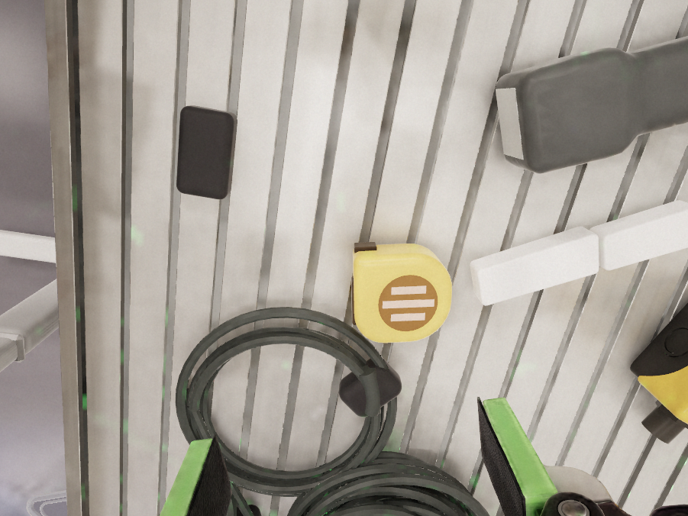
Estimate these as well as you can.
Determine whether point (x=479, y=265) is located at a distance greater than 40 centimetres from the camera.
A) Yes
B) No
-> B
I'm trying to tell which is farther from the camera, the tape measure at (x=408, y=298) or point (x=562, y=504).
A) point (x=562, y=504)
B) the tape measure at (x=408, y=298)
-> B
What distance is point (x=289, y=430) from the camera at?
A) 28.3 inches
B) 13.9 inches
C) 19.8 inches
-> B
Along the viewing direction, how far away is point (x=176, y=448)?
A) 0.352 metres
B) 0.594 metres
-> A
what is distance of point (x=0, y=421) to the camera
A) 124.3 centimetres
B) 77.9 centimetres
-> A
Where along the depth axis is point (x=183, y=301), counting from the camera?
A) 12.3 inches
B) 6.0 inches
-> A
